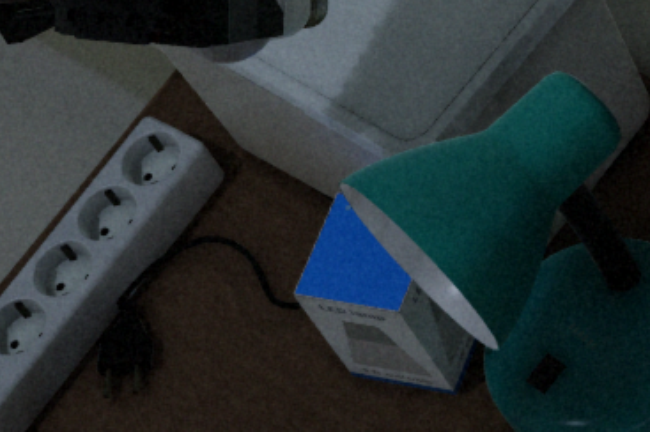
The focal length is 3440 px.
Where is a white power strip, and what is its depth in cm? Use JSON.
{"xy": [105, 257], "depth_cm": 206.3}
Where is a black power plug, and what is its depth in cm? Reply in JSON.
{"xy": [135, 356], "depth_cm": 204.0}
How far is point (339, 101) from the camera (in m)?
1.89
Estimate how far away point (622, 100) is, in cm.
197.1
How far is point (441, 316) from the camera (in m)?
1.92
